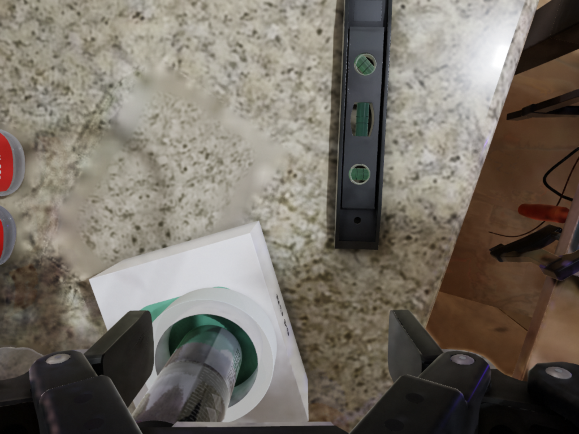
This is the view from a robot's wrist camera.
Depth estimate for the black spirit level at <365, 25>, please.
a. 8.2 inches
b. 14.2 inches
b. 14.2 inches
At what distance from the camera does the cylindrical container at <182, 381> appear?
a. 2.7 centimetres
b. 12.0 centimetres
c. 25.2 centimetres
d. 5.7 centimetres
c. 25.2 centimetres
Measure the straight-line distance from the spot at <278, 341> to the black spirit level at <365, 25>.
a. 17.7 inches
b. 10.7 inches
b. 10.7 inches
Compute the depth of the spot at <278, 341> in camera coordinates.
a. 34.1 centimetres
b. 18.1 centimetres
a. 34.1 centimetres
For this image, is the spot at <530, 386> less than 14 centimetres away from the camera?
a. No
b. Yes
b. Yes
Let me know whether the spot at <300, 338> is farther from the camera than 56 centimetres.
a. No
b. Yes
a. No
